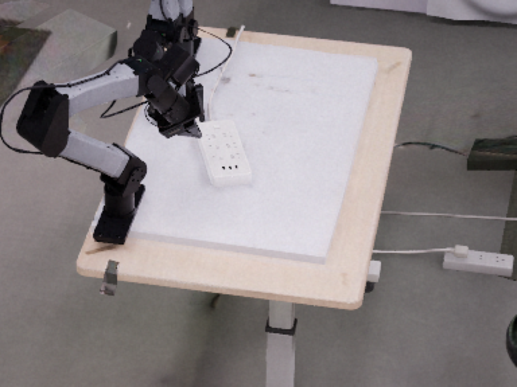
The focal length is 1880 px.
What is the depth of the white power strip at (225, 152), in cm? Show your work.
True size ≈ 9.2 cm
Edge pixels: (204, 159), (242, 147)
Size in the image = sqrt((242 - 204)^2 + (159 - 147)^2) = 40 px
Distance = focal length * true size / size in the image = 1880 * 9.2 / 40 = 432.4 cm
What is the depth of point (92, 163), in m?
3.814
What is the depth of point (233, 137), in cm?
416.2
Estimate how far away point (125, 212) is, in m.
3.937
